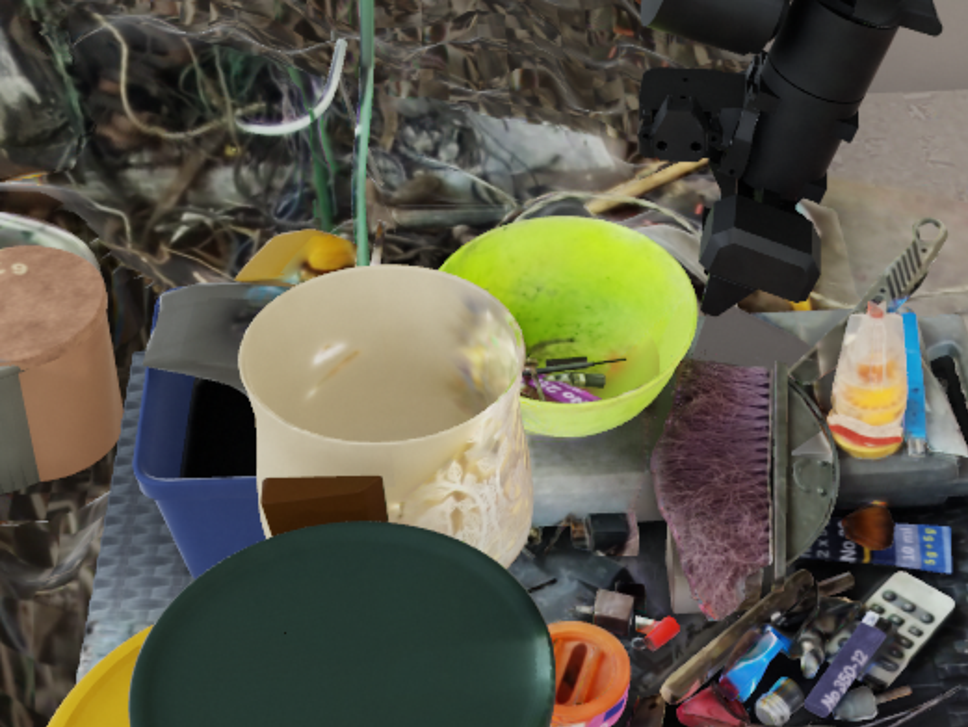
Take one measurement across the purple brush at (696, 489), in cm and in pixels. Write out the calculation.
Actual size ≈ 7.4 cm
Endpoints: (654, 489), (771, 489)
Apparent size = 771 - 654 = 117 px
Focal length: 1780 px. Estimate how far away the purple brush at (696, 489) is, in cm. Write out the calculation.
Depth = focal length × actual size / apparent size = 1780 × 7.4 / 117 = 112.6 cm
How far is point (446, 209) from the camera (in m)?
2.439
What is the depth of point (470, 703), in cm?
73.9
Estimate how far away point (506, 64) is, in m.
2.636
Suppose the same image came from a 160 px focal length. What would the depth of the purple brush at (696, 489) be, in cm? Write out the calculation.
Depth = focal length × actual size / apparent size = 160 × 7.4 / 117 = 10.1 cm
